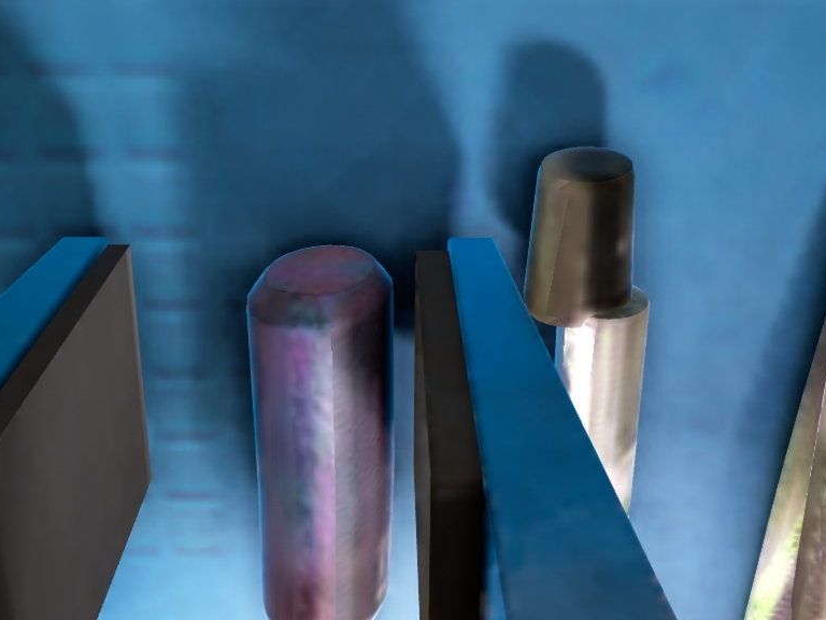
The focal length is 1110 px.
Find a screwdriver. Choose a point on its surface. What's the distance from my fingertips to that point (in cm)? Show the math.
Where the fingertips would meet: at (281, 361), depth ≈ 10.5 cm
Screwdriver: at (312, 365), depth ≈ 9.6 cm
Forward = object depth - fingertip depth = 9.6 - 10.5 = -0.9 cm
Right of the fingertips ≈ 0.3 cm
Down from the fingertips ≈ 0.0 cm
Total distance = sqrt(forward^2 + right^2 + down^2) = sqrt((-0.9)^2 + 0.3^2 + 0.0^2) = 0.9 cm
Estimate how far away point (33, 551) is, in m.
0.07
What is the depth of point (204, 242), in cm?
10.7
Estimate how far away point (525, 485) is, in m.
0.06
